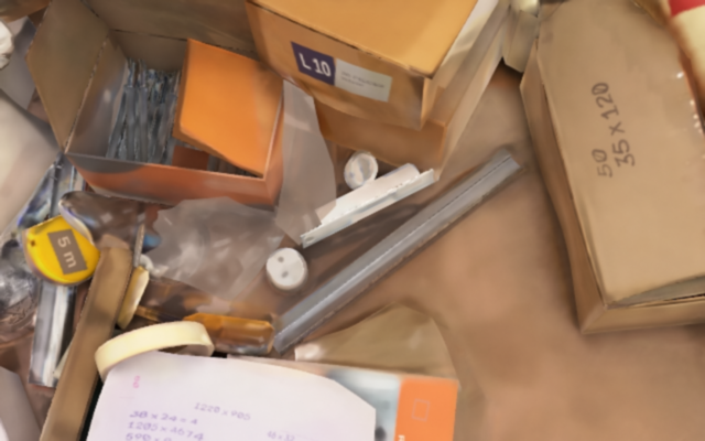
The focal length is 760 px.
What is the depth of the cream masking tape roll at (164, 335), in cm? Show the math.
True size ≈ 8.2 cm
Opposite edges: (95, 362), (208, 334)
Size in pixels = √((208 - 95)² + (362 - 334)²) = 116 px
Distance from the camera = focal length · true size / size in pixels = 760 · 8.2 / 116 = 53.7 cm
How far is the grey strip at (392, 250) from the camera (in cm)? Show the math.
True size ≈ 26.3 cm
Opposite edges: (273, 343), (512, 158)
Size in pixels = √((512 - 273)² + (343 - 158)²) = 302 px
Distance from the camera = focal length · true size / size in pixels = 760 · 26.3 / 302 = 66.2 cm
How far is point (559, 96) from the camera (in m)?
0.606
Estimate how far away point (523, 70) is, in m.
0.690
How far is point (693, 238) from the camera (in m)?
0.524
